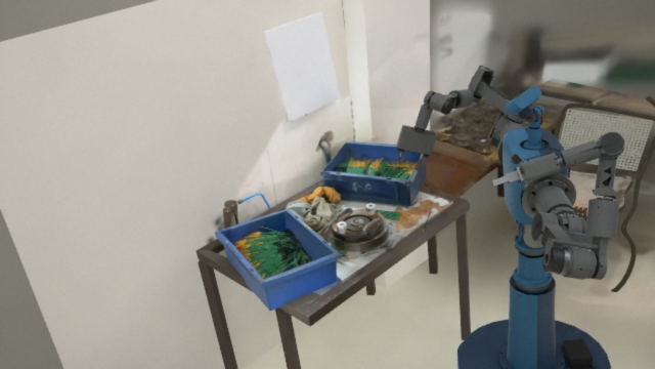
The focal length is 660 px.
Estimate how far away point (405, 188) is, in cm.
279.7
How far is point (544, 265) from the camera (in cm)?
164.2
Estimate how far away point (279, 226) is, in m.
2.675
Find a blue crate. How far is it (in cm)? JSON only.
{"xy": [281, 284], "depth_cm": 228.2}
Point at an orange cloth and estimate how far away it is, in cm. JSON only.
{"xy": [330, 195], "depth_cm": 286.8}
